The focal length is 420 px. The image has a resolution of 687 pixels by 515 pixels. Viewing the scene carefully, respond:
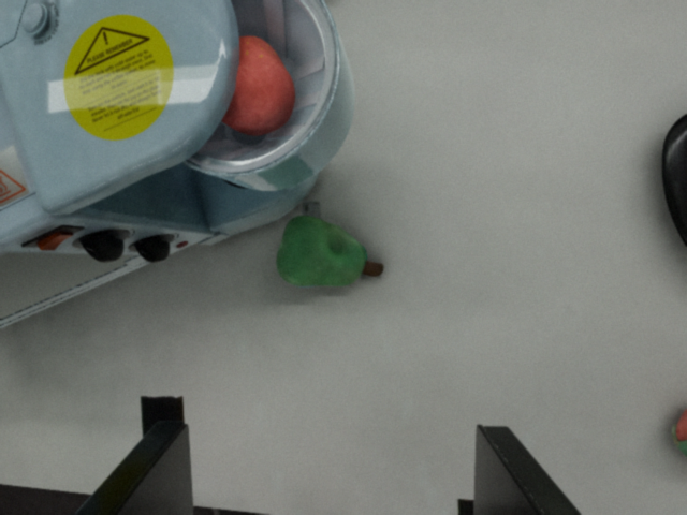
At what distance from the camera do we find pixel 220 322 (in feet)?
1.406

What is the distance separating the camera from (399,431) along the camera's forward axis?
0.390 metres

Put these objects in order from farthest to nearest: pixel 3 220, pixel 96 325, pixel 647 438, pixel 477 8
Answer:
1. pixel 96 325
2. pixel 477 8
3. pixel 647 438
4. pixel 3 220

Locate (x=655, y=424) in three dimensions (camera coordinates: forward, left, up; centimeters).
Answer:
(34.8, -26.1, -14.0)

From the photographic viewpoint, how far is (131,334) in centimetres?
44.9

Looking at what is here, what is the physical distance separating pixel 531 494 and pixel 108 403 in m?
0.496

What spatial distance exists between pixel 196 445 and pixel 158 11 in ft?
1.291

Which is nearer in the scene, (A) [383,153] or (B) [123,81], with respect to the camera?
(B) [123,81]

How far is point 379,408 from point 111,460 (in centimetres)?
30.3

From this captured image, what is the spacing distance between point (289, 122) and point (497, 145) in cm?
21.5

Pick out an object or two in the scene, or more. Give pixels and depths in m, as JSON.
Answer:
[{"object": "green toy pear", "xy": [302, 244], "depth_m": 0.347}, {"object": "toy fruit", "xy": [254, 94], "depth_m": 0.218}]

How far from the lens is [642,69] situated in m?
0.354

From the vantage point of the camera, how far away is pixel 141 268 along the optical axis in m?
0.448

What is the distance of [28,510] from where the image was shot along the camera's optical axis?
1387 mm

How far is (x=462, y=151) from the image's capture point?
383 mm

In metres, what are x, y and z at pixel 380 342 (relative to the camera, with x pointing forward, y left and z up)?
(0.395, -0.035, -0.081)

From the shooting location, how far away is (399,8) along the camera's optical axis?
1.300 feet

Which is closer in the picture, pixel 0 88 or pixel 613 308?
pixel 0 88
